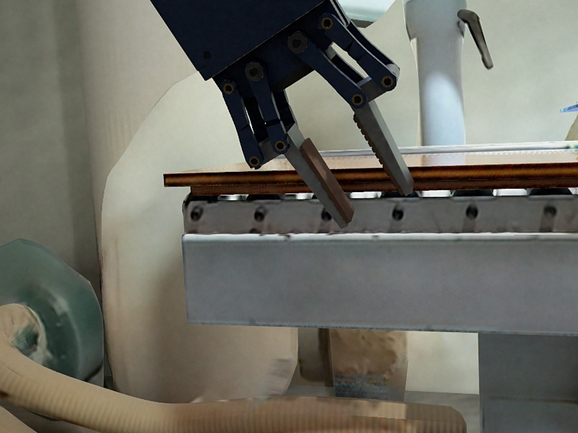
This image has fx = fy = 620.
Could you estimate how far point (293, 198) is from the camera in inches? No need to be exact.
Answer:
Roughly 18 inches.
Looking at this photo, would you say point (179, 34) is nearer to the camera than point (246, 174)? Yes or no?
Answer:
Yes.
Where along the depth axis is point (263, 157), counting from the camera in inches? No need to be exact.
Answer:
Roughly 14 inches.
Could you work out the distance between point (330, 172) and point (246, 174) in inches? No need to be exact.
Answer:
Roughly 2 inches.
How much is the distance from point (293, 198) to point (448, 172) in inches? No need to be exact.
Answer:
Roughly 5 inches.
Could you estimate how far point (448, 172) is from the camera in inches? No need to be exact.
Answer:
Roughly 14 inches.
